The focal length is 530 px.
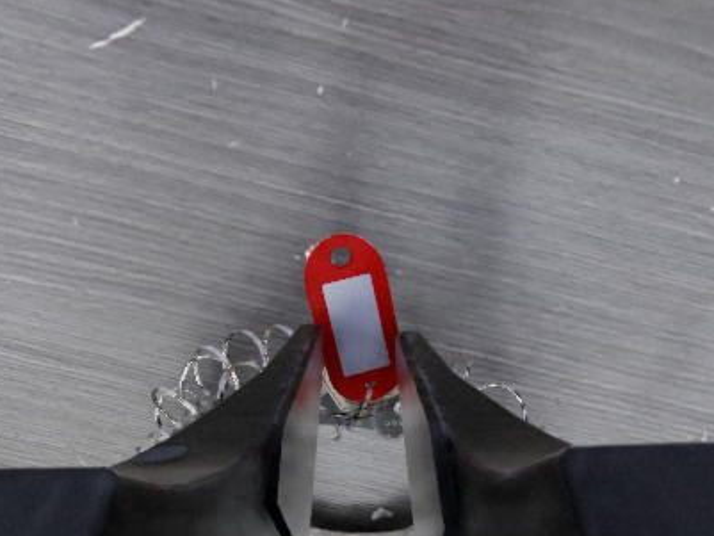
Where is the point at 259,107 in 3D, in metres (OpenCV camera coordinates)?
(-0.040, -0.066, 0.218)

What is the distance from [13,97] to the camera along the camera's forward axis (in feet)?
0.74

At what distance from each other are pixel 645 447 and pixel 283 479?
6.2cm

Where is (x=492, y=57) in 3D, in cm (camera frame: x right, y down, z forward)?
(5.4, -8.4, 20.7)

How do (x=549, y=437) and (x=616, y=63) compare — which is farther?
(x=616, y=63)

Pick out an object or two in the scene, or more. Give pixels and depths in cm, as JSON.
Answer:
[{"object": "silver keyring", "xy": [210, 399], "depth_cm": 18.4}]

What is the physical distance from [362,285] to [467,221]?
9.6 cm

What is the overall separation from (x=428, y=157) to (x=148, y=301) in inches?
5.44

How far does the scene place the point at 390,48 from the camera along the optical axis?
0.21m

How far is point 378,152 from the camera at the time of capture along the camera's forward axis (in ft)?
0.72

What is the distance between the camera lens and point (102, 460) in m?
0.26

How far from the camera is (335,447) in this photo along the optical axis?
0.25 metres

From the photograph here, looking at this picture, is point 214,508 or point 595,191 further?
point 595,191

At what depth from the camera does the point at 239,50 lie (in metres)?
0.21

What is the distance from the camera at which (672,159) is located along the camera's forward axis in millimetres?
210

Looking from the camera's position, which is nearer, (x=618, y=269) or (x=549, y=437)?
(x=549, y=437)

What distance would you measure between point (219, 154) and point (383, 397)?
0.421 ft

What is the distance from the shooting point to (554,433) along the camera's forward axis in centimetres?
23.9
